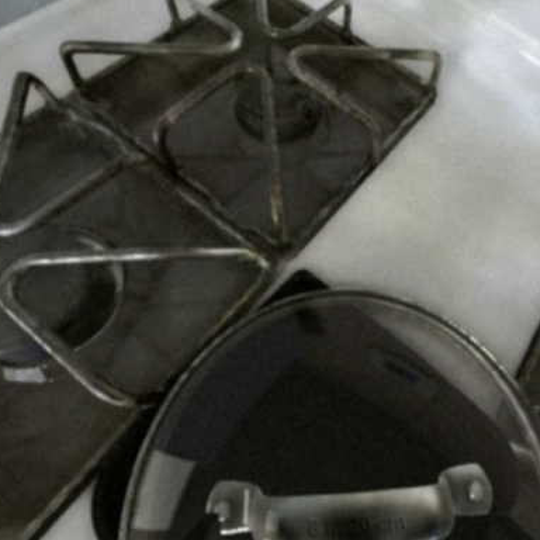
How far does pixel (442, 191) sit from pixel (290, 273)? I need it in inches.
Straight line: 5.6 in.
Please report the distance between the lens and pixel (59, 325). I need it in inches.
7.6 in from the camera.
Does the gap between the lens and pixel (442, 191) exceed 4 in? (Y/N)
Y.
